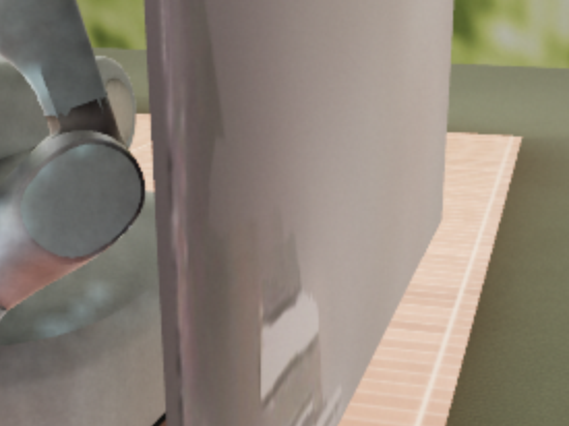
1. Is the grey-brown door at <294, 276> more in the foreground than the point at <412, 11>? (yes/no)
yes
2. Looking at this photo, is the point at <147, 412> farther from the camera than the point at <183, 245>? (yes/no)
yes
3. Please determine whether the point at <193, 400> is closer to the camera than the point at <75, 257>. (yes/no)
yes
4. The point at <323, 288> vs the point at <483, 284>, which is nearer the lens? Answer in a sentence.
Comparing the point at <323, 288> and the point at <483, 284>, the smaller distance from the camera belongs to the point at <323, 288>.
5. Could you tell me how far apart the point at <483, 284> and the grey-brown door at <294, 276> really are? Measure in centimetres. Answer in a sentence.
From the point at <483, 284> to the grey-brown door at <294, 276> it is 122.8 centimeters.
